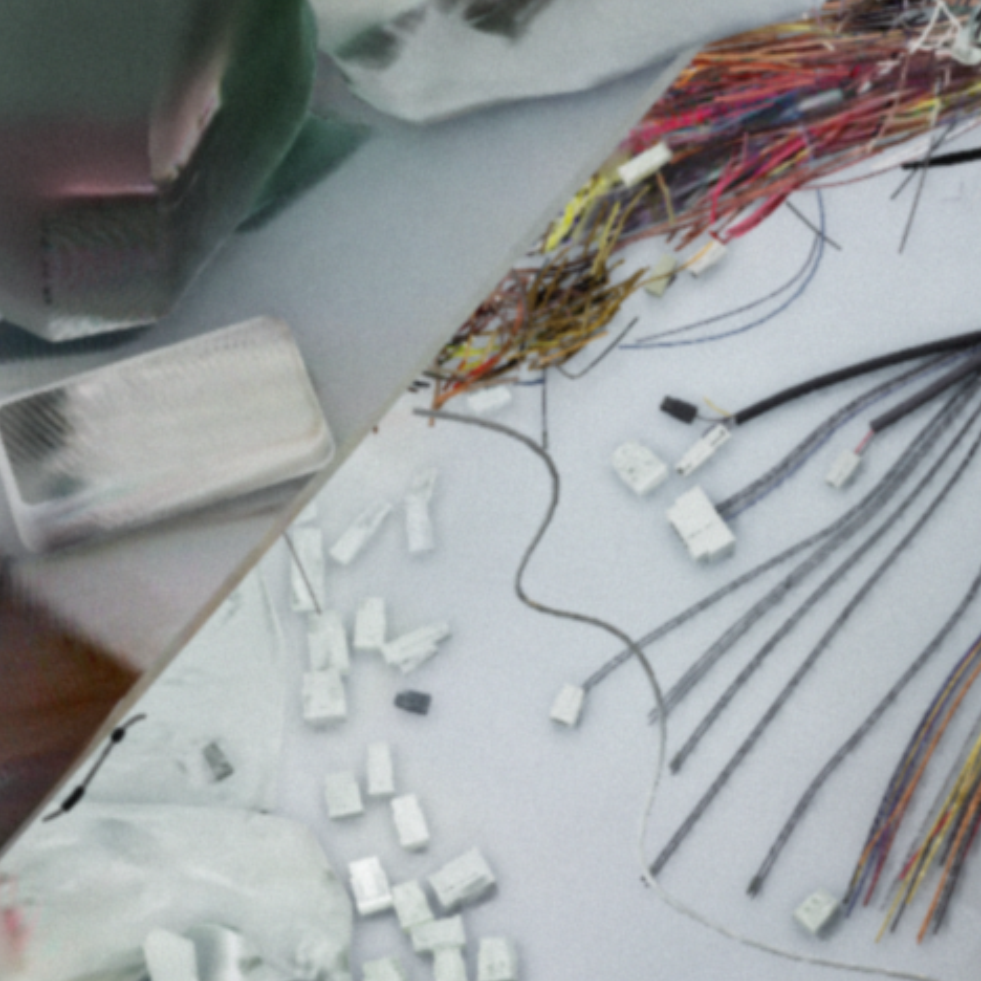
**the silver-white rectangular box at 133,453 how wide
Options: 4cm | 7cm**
7cm

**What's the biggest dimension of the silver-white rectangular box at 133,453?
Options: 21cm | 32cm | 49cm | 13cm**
13cm

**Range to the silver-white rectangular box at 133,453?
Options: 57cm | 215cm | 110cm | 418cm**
215cm

